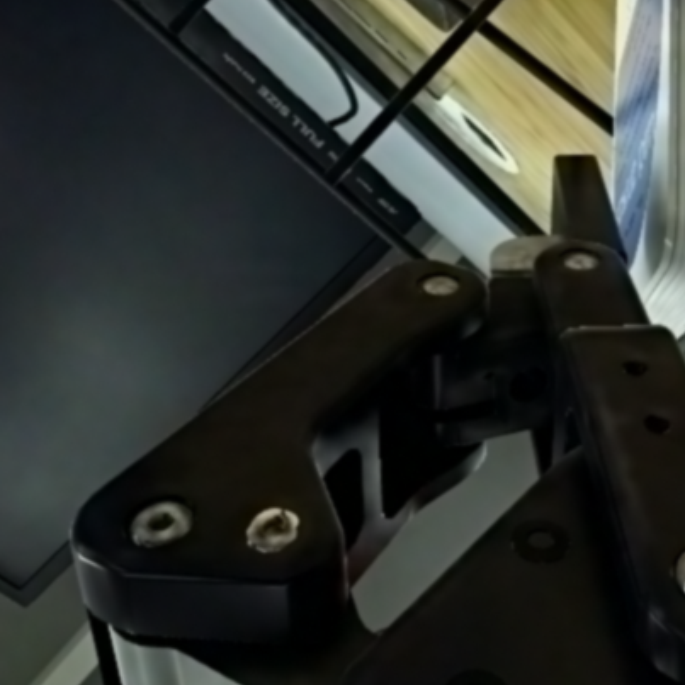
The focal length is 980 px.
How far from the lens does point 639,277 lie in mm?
172

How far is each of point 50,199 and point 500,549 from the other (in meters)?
0.632

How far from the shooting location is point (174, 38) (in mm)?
280

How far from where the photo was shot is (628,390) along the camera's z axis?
9.3cm

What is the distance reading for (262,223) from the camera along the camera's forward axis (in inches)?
27.08

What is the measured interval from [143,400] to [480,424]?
24.94 inches

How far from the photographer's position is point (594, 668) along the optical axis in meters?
0.076

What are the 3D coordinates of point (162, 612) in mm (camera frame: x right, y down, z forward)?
(-15, 22, 87)

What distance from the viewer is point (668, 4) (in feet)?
0.485

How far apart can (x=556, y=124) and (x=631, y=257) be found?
314 millimetres

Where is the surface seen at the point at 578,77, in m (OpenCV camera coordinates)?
(0.098, -0.110, 0.393)

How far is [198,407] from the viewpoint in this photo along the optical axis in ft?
2.444

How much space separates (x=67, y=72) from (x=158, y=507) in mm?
600

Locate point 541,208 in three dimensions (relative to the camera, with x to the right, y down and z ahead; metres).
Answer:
(0.146, -0.098, 0.706)

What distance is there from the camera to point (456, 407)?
126 millimetres

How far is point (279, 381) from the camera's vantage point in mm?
106

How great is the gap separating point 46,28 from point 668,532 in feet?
2.052
